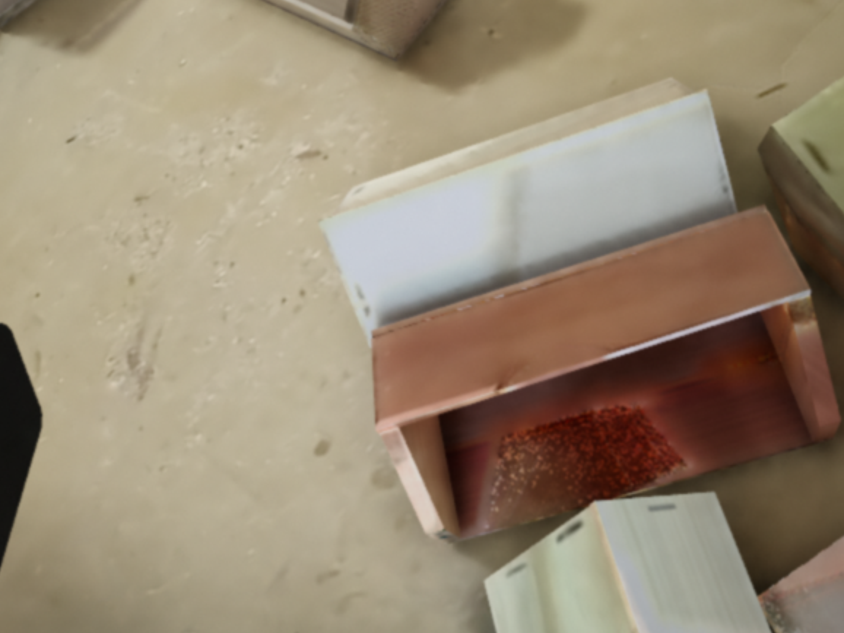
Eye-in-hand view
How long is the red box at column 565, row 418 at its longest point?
Approximately 122 mm.
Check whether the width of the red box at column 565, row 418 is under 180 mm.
Yep.
